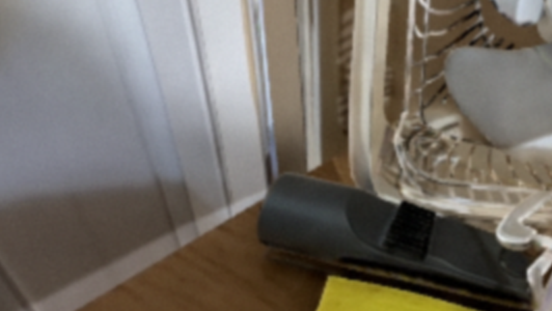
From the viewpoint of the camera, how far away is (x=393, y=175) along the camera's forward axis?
0.741 feet

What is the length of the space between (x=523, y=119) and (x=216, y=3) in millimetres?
173

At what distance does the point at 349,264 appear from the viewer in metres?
0.159

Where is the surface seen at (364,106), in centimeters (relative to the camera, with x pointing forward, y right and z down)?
(16.6, 4.2, -2.0)

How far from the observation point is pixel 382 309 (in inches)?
5.14

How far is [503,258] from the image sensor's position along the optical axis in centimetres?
14.1

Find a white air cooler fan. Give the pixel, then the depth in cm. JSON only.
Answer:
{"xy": [536, 135], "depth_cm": 17.9}

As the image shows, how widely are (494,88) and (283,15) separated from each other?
10.70 inches

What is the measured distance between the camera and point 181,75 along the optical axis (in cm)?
28.6

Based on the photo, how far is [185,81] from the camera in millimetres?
286

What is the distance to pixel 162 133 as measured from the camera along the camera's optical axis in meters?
0.333

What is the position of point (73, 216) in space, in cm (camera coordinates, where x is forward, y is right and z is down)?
(35.2, -13.6, 5.1)

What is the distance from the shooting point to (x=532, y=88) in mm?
176

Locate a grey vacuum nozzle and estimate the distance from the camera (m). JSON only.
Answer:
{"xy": [310, 220], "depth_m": 0.163}
